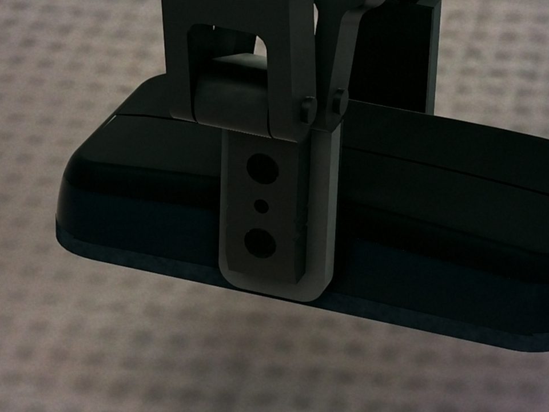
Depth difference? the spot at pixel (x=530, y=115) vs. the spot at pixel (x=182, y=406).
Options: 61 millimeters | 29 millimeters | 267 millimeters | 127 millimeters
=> 127 millimeters
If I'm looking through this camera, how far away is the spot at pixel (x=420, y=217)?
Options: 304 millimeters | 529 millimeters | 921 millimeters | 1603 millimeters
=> 529 millimeters
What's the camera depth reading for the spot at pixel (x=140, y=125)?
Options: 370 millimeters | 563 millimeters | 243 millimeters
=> 563 millimeters
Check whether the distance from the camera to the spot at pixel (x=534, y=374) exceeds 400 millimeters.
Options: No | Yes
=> Yes
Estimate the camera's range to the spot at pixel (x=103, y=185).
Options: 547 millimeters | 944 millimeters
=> 547 millimeters
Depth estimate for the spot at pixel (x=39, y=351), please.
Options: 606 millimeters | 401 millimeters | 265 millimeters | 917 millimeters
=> 606 millimeters
